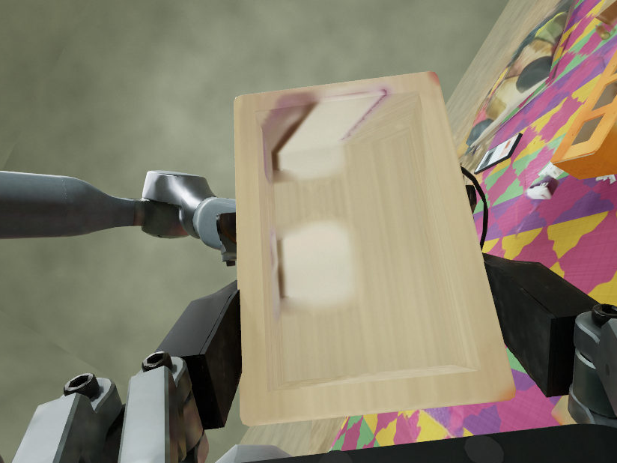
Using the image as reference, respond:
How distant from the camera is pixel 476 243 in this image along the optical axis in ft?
0.345

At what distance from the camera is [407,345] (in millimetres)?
129

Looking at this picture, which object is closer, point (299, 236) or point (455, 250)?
point (455, 250)

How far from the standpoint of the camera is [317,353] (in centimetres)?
13.2

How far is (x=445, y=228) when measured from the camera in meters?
0.114

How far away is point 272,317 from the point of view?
0.120 meters

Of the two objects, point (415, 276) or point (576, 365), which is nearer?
point (576, 365)

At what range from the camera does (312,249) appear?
14.4 cm

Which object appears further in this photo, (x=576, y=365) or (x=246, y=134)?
(x=246, y=134)

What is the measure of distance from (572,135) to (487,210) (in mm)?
156

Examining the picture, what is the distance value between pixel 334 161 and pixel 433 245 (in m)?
0.055

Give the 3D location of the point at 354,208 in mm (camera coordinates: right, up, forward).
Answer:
(19, 10, 147)

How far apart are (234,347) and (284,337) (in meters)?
0.039

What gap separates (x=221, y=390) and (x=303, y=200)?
0.084 m

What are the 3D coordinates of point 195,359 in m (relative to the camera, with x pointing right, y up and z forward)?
(-0.024, -0.028, 0.079)

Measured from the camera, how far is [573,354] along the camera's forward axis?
7.5cm

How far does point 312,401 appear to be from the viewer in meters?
0.098
